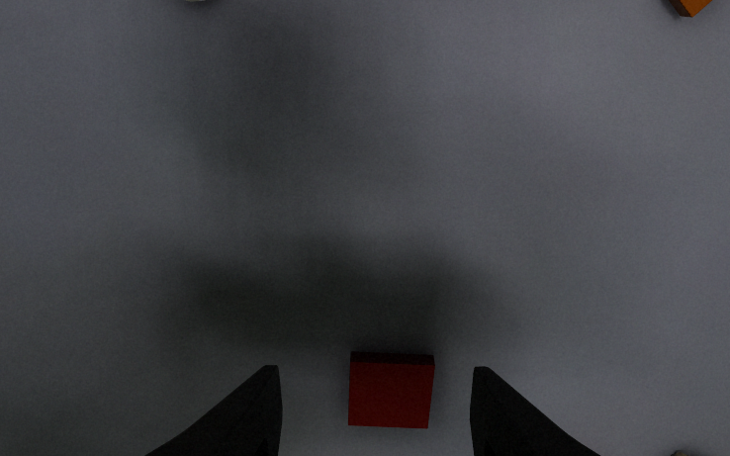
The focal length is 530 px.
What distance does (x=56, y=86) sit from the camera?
133 mm

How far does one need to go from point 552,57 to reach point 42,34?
122 millimetres

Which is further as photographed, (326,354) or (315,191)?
(326,354)

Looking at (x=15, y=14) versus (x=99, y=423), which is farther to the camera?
(x=99, y=423)

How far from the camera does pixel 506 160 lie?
139 millimetres

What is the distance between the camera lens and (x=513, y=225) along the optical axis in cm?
14.6

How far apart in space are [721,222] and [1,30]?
0.191 meters

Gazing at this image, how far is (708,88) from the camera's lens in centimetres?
13.0

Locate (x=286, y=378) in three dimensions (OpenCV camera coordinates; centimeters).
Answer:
(-2.5, 4.8, 17.0)

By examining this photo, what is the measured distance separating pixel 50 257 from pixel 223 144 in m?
0.063

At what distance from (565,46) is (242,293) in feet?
0.357

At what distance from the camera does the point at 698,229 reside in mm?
146

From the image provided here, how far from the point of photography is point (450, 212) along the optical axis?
145 mm

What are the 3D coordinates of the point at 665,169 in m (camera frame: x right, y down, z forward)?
(0.079, -0.015, 0.139)

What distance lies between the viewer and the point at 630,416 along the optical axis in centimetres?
17.4

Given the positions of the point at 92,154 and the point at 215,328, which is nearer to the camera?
the point at 92,154

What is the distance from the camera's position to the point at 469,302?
0.515ft
